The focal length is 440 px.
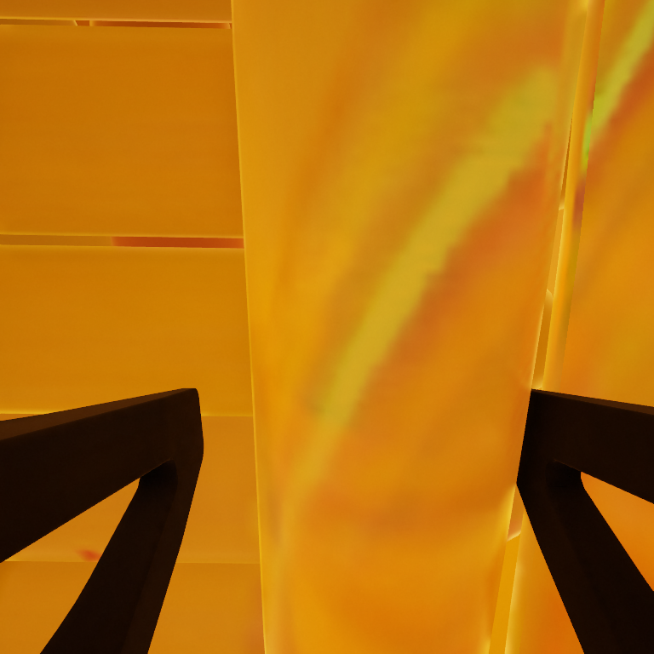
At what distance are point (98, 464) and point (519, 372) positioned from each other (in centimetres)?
5.7

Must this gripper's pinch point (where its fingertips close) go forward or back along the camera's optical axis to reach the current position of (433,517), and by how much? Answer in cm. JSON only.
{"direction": "back", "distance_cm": 1.9}

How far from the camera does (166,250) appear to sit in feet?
0.41

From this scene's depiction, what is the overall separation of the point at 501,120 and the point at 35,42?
104 millimetres

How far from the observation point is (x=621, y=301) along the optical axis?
0.07m

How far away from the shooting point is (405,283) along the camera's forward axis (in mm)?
54

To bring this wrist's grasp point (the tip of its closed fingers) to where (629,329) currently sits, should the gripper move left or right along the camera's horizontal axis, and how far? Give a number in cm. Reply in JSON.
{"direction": "right", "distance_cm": 4.2}

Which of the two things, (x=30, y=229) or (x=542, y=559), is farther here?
(x=30, y=229)

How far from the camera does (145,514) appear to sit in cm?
6.6

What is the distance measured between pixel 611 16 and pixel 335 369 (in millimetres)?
67

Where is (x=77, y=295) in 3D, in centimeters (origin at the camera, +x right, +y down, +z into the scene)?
(-6.4, -0.8, 11.2)

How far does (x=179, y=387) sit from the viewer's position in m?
0.12

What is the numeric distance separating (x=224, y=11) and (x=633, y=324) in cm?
11.3

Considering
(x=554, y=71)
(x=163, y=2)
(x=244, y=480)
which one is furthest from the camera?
(x=244, y=480)

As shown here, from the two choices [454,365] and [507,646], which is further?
[507,646]

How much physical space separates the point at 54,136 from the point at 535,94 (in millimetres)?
96

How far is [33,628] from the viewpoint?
14.5 centimetres

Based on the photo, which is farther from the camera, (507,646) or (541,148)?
(507,646)

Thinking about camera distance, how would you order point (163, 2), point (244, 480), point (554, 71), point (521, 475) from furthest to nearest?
point (244, 480) > point (163, 2) > point (521, 475) > point (554, 71)

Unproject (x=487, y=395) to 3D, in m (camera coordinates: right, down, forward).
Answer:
(0.023, 0.010, 0.062)

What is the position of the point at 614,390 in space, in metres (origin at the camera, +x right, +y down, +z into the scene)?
(0.047, 0.010, 0.071)

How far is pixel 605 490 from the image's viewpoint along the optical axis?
2.94 inches

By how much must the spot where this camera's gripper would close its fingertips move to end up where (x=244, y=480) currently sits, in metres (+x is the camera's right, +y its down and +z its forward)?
(-0.030, 0.028, 0.045)

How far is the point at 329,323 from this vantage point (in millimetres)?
58

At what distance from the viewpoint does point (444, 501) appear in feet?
0.21

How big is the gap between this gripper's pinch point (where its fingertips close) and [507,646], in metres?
0.08

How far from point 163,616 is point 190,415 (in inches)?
4.36
